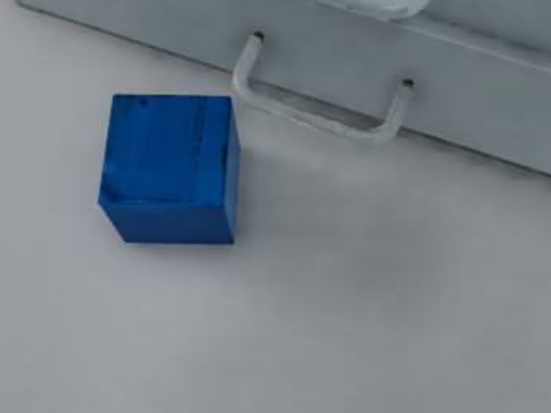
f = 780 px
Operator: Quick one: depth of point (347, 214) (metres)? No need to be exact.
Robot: 0.34 metres
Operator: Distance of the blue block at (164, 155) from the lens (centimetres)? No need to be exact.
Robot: 31 centimetres
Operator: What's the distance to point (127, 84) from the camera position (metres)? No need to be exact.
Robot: 0.37 metres
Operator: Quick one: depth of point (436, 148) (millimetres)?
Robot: 355 millimetres
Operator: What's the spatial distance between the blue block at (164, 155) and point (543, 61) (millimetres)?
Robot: 146 millimetres
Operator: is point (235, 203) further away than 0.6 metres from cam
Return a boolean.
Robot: False
